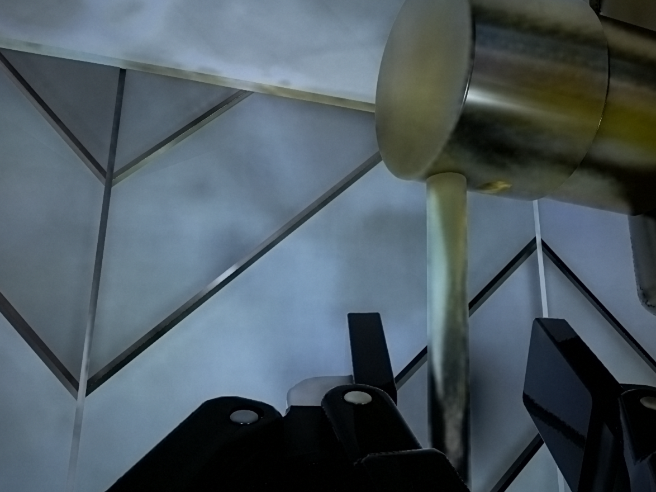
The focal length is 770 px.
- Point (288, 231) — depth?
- ~0.248 m
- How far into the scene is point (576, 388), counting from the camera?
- ~0.140 m
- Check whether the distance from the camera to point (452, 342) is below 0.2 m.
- yep
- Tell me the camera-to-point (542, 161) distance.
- ~0.154 m
